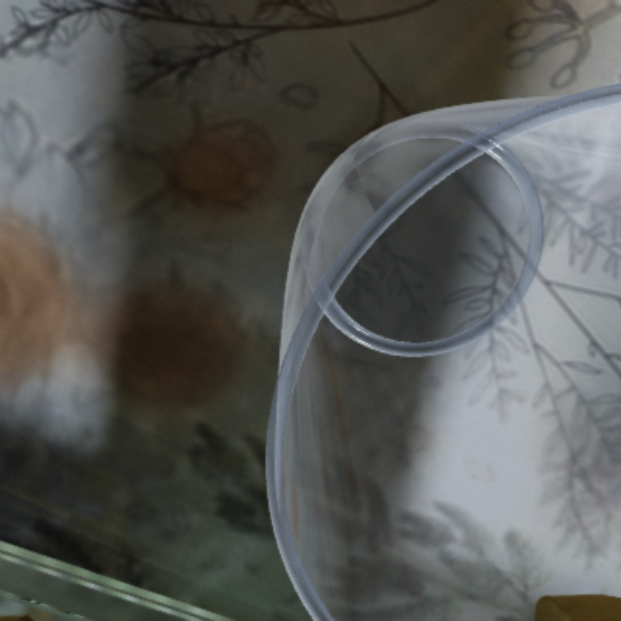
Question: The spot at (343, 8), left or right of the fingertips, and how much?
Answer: right by 18 millimetres

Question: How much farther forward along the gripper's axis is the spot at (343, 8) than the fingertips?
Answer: 125 millimetres

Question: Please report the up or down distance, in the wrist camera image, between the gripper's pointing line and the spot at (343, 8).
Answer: up by 39 millimetres

